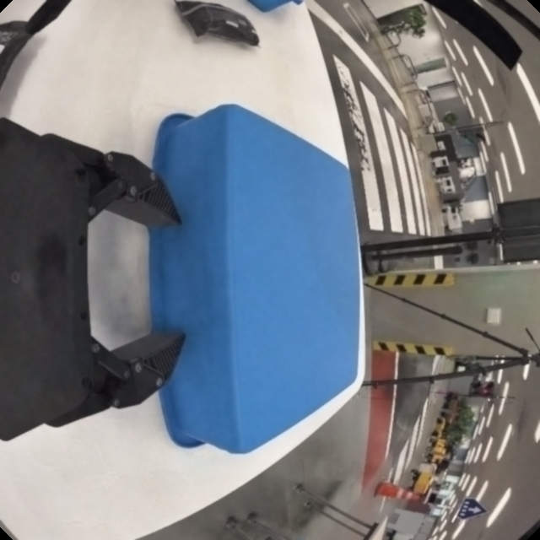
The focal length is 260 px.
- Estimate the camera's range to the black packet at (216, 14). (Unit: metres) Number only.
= 0.197
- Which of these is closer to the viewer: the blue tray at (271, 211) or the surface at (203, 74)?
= blue tray at (271, 211)
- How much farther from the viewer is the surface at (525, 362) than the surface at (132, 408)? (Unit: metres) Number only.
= 0.537
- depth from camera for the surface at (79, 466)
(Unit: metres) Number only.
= 0.126
